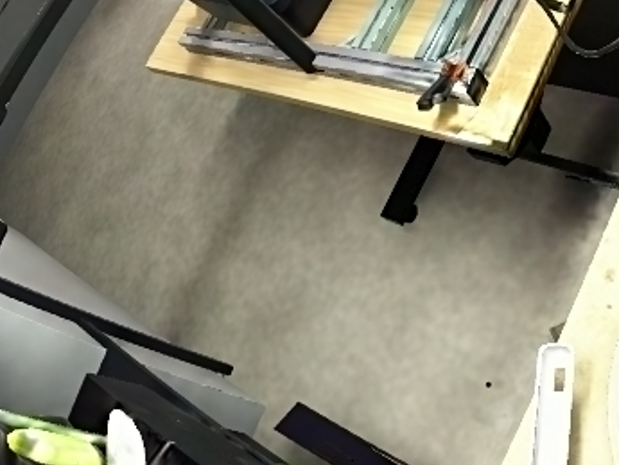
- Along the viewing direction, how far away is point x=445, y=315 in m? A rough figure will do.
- approximately 1.7 metres
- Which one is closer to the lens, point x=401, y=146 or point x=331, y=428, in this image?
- point x=331, y=428
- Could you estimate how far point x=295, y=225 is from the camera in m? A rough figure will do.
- approximately 2.2 metres
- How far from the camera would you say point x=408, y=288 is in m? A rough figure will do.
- approximately 1.8 metres
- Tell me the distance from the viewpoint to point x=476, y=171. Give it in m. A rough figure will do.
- approximately 1.9 metres
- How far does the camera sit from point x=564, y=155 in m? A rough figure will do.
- approximately 1.7 metres
